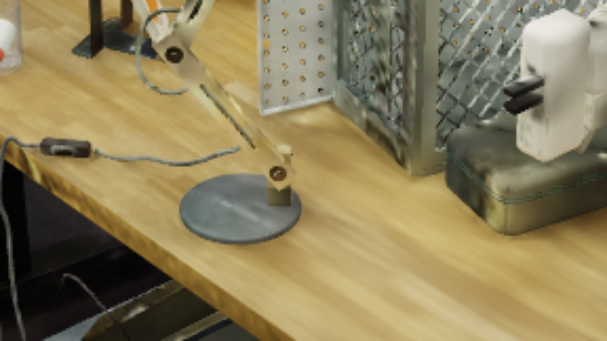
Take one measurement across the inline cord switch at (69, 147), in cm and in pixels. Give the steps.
Actual size ~ 6.7 cm
Endpoints: (40, 145), (92, 150)
Size in the image = sqrt((92 - 40)**2 + (150 - 145)**2) = 52 px
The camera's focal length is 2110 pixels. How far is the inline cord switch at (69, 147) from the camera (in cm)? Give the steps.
Depth = focal length * actual size / size in the image = 2110 * 6.7 / 52 = 271.9 cm
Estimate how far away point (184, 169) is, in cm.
267.7
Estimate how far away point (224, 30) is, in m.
2.975
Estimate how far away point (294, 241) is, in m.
2.548
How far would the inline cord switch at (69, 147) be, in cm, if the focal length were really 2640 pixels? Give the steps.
Depth = focal length * actual size / size in the image = 2640 * 6.7 / 52 = 340.2 cm
